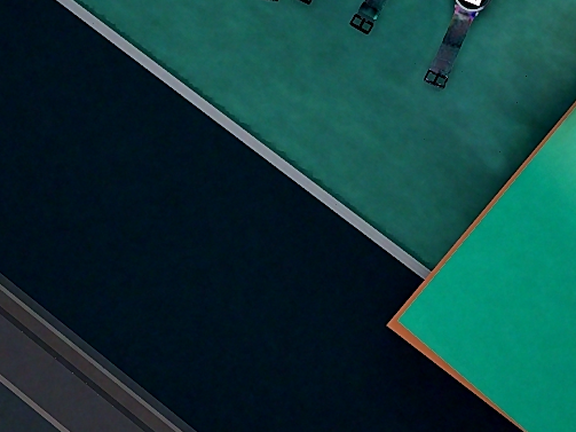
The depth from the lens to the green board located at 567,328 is 1.4 m.
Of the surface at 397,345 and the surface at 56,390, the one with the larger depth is the surface at 397,345.
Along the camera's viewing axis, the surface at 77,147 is 1.5 m out.
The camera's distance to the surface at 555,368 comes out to 1.4 m.
